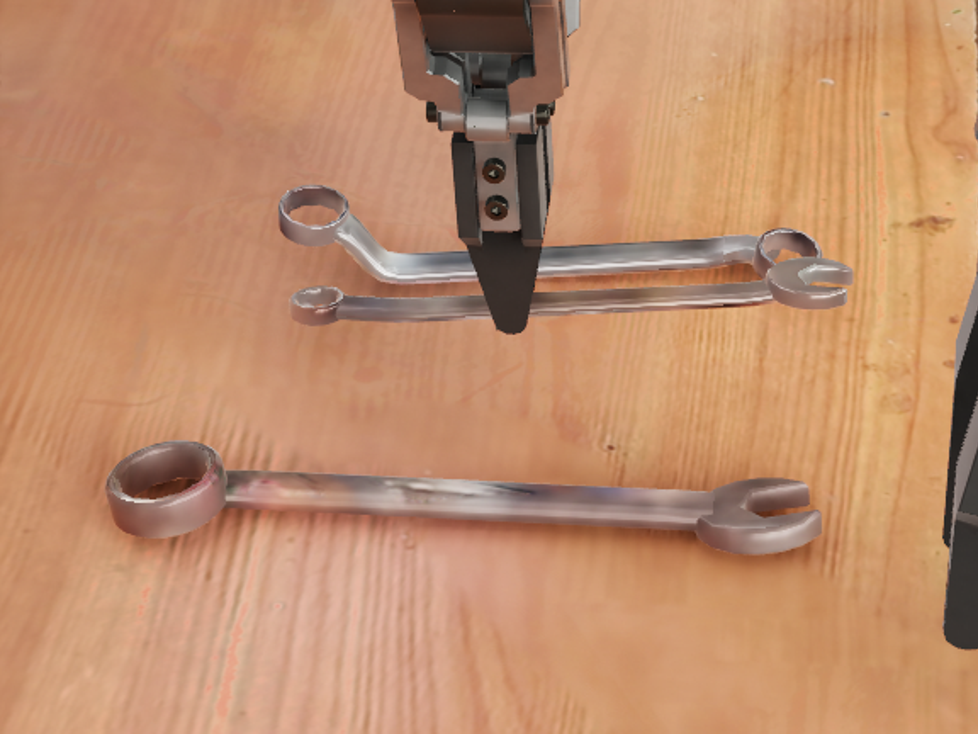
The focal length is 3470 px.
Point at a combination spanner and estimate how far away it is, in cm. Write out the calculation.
Pixel: (736, 508)
Edge pixels: (105, 487), (799, 507)
Size in pixels = sqrt((799 - 105)^2 + (507 - 487)^2) = 694 px
Actual size: about 16.6 cm
Depth = focal length * actual size / size in pixels = 3470 * 16.6 / 694 = 83.0 cm
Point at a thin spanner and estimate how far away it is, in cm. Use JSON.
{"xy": [793, 284], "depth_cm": 84.3}
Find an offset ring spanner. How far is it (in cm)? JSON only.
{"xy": [759, 254], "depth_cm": 90.1}
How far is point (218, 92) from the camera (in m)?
1.003
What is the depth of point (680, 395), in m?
0.870
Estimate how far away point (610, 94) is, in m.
1.001
